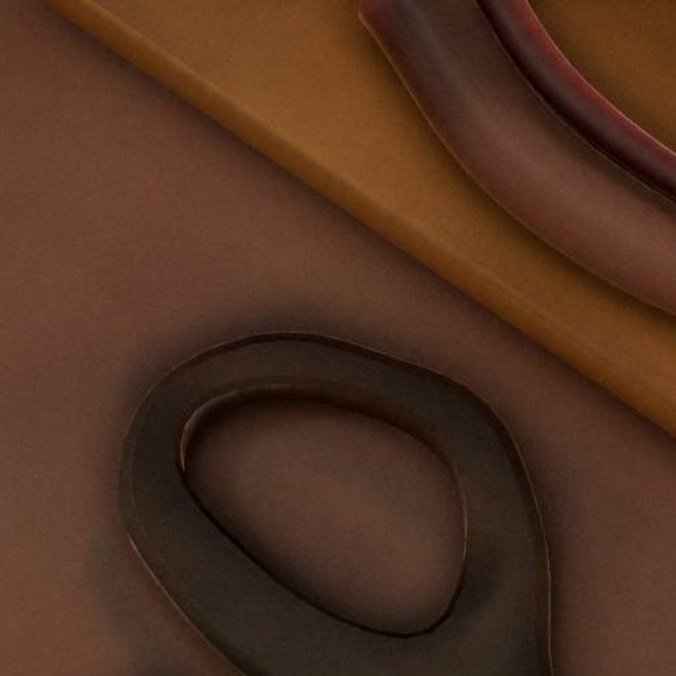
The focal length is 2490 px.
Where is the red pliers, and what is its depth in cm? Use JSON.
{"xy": [467, 72], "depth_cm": 31.7}
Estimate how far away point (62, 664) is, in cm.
32.0
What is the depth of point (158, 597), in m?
0.32
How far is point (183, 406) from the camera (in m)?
0.32
